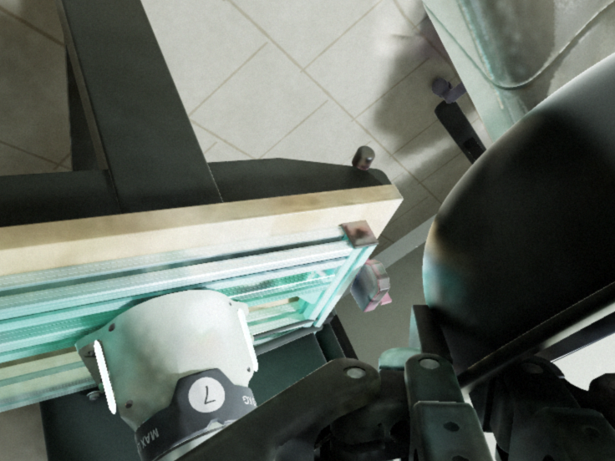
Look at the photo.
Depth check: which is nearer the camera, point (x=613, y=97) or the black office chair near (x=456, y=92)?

point (x=613, y=97)

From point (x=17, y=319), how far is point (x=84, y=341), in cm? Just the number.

7.1

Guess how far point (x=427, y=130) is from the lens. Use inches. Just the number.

72.2

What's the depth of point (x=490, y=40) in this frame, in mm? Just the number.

153

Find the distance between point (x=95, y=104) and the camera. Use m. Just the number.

0.600

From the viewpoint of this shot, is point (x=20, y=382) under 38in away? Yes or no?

Yes

